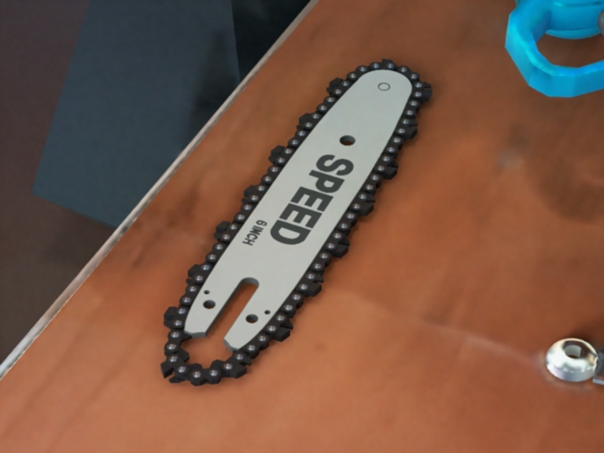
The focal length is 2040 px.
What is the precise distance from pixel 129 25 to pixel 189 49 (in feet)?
0.288

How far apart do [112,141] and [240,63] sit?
0.219m

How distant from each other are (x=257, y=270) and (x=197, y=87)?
1.357 meters

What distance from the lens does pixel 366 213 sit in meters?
0.798

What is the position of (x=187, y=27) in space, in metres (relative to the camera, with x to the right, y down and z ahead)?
(-0.121, -0.212, 2.165)

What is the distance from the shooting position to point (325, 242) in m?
0.785

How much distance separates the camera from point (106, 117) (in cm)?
214.3

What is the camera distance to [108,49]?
85.70 inches

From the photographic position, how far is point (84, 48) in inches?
86.15

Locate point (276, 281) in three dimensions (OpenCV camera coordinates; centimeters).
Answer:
(-1.0, 2.1, 76.9)

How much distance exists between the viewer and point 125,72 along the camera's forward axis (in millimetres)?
2153

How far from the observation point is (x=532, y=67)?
77.9cm

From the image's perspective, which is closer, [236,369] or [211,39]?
[236,369]

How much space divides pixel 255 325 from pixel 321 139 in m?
0.108

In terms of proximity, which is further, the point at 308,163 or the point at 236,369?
the point at 308,163

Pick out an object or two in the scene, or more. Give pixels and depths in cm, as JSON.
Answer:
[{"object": "silver guide bar", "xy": [277, 239], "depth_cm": 78.6}, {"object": "black saw chain", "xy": [249, 350], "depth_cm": 74.3}, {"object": "silver nut", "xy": [565, 370], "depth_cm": 73.5}]

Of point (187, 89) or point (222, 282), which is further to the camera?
point (187, 89)

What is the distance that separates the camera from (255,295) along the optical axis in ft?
2.506
